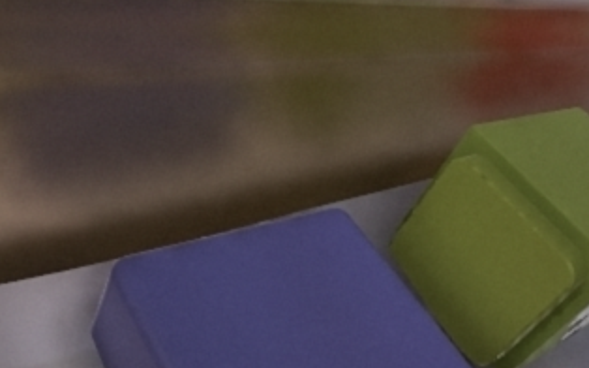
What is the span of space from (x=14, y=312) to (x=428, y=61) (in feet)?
0.246

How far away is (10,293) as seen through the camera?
78 millimetres

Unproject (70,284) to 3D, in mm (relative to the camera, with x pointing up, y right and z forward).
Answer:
(-13, -30, 84)

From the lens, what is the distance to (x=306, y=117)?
100mm

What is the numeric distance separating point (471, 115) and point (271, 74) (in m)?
0.065

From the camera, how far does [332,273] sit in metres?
0.086

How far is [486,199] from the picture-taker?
101 millimetres

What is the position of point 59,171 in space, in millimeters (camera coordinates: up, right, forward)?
(1, -28, 76)

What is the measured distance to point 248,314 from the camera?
7.5 centimetres

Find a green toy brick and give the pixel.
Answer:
[559, 196]

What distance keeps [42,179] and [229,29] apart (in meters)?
0.029

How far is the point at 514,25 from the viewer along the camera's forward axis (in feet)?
0.380

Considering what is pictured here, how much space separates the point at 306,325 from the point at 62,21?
0.144ft

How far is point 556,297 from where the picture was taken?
95mm

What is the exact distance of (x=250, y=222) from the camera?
114 mm
